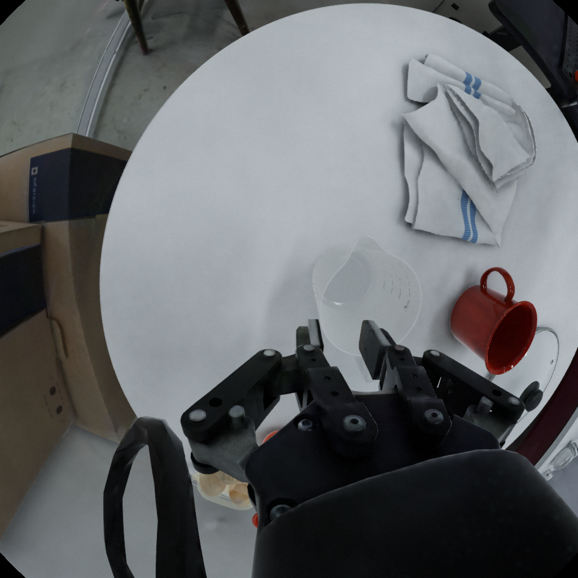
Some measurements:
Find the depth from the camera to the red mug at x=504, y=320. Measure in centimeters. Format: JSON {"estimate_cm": 27.1}
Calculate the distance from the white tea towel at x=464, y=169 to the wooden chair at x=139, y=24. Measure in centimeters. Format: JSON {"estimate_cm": 110.5}
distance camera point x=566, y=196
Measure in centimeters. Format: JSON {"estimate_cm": 25.4}
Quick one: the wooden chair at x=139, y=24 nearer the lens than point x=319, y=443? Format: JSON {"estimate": false}
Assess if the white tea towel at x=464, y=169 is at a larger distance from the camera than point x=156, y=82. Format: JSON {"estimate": false}
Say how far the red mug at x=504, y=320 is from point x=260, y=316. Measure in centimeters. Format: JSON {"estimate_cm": 31.0}
